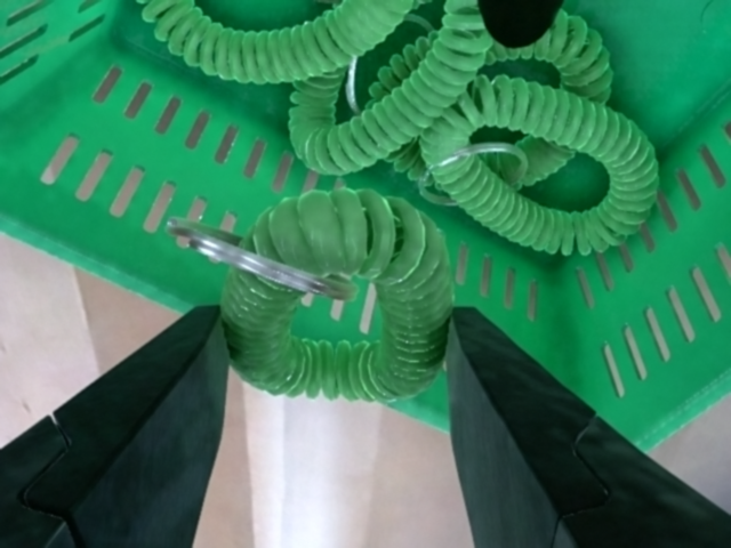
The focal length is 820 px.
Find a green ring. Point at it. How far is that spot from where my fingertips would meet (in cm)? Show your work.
Where the fingertips would meet: pixel (336, 325), depth ≈ 12.2 cm
Green ring: pixel (377, 225), depth ≈ 9.4 cm
Ahead = object depth − fingertip depth = 9.4 − 12.2 = -2.8 cm
Right of the fingertips ≈ 0.6 cm
Down from the fingertips ≈ -1.3 cm
Straight-line distance = √(ahead² + right² + down²) = √((-2.8)² + 0.6² + (-1.3)²) = 3.1 cm
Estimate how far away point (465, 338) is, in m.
0.107
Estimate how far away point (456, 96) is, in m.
0.165
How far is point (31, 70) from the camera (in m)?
0.157
